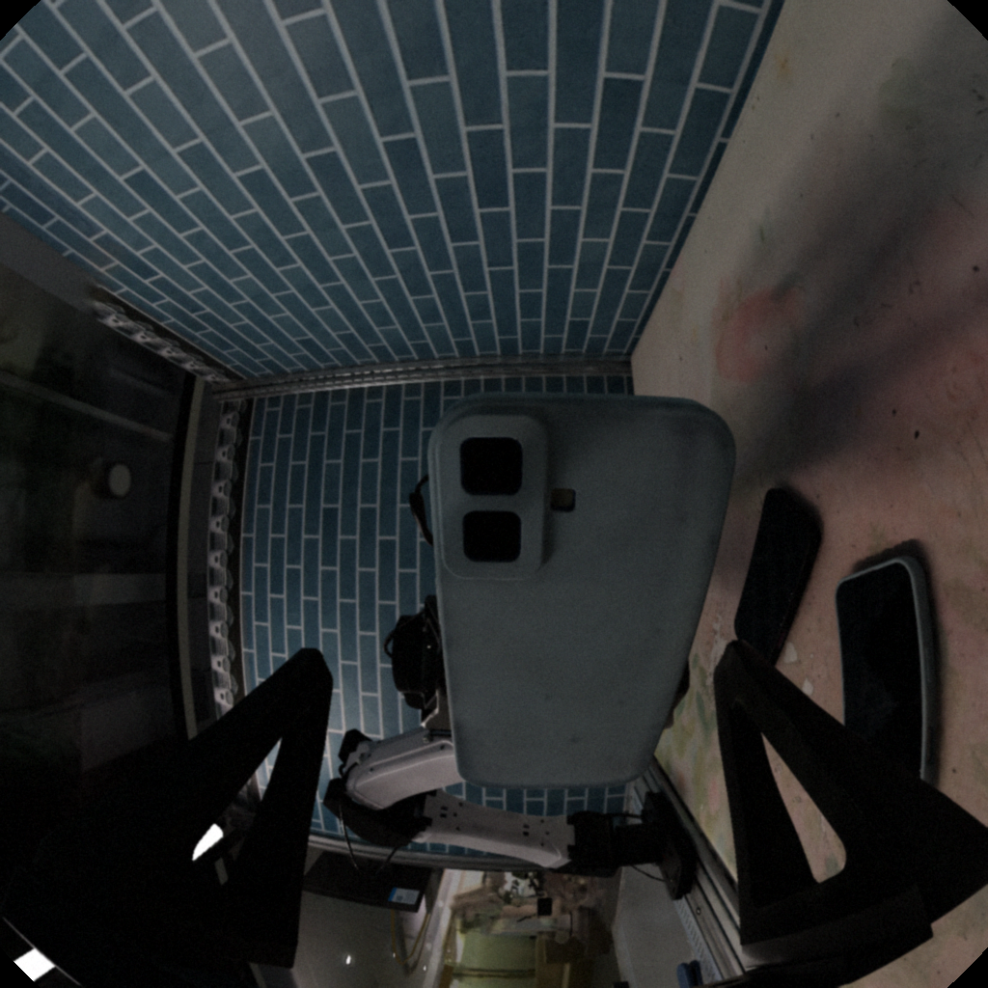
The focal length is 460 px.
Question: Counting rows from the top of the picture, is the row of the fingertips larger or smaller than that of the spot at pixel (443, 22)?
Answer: Larger

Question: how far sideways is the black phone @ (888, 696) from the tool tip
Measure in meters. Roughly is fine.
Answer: Right 0.20 meters

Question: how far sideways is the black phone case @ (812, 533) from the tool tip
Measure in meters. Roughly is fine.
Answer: Right 0.20 meters

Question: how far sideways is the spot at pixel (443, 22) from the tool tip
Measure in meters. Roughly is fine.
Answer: Left 0.06 meters

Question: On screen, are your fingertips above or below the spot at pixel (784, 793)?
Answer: Above

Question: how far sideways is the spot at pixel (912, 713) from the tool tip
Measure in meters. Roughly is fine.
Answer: Right 0.20 meters

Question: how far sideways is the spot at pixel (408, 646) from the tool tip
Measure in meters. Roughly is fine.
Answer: Left 0.07 meters

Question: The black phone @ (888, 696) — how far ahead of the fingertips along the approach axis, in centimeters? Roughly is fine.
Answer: 3 centimeters

